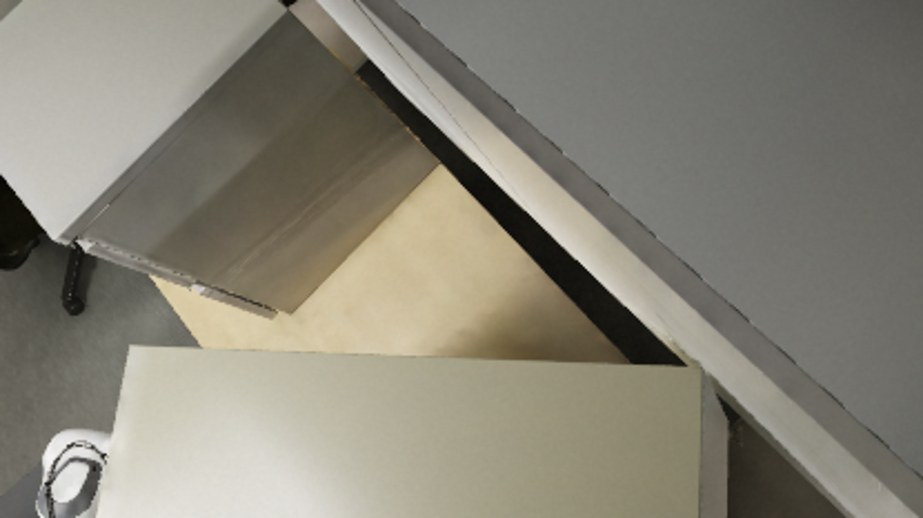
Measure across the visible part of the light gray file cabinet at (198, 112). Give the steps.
Actual span ≈ 47.1 cm
Opposite edges: (67, 244), (295, 16)
Span in the image = √((295 - 67)² + (244 - 16)²) = 322 px
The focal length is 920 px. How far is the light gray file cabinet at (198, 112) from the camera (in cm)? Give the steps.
Depth = focal length · actual span / span in the image = 920 · 47.1 / 322 = 134.6 cm
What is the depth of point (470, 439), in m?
1.034
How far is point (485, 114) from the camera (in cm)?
64.8
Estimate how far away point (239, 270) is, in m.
1.718
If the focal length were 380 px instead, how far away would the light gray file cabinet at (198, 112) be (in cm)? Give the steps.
Depth = focal length · actual span / span in the image = 380 · 47.1 / 322 = 55.6 cm
